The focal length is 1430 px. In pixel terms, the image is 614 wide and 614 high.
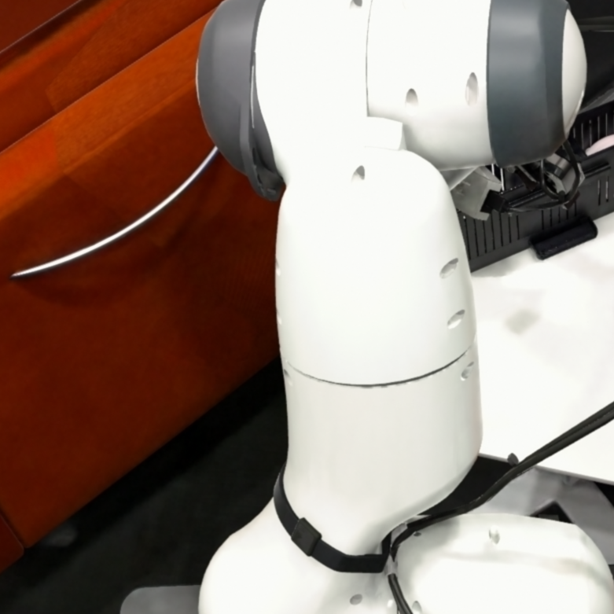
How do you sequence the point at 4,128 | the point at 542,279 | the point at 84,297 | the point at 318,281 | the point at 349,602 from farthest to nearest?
1. the point at 84,297
2. the point at 4,128
3. the point at 542,279
4. the point at 349,602
5. the point at 318,281

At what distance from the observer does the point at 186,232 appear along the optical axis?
6.076ft

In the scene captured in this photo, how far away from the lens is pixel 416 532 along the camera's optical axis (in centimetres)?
85.9

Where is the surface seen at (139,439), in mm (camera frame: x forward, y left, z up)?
(2058, 241, -191)

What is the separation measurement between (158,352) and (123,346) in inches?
2.86

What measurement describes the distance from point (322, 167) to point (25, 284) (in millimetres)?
1030

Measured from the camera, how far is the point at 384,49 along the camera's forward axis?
29.59 inches

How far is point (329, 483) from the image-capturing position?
789 mm

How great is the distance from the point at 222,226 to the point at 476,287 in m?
0.442

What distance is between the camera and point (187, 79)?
1.697m

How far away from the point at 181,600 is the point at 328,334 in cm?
65.2

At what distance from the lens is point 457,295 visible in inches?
29.47

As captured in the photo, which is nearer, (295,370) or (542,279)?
(295,370)

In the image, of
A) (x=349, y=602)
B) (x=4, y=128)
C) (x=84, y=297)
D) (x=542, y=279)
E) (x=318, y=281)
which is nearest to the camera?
(x=318, y=281)

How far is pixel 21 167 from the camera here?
1.649 m

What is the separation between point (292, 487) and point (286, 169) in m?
0.184

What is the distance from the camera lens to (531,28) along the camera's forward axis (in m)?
0.740

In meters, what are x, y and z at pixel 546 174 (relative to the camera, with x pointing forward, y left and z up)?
(1.392, -0.234, 0.129)

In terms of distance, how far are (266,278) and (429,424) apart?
4.189 ft

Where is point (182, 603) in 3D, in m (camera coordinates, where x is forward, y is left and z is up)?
(1.323, 0.115, -0.275)

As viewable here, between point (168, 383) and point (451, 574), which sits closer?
point (451, 574)

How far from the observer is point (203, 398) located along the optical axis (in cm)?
210.2

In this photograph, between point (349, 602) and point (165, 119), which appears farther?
point (165, 119)
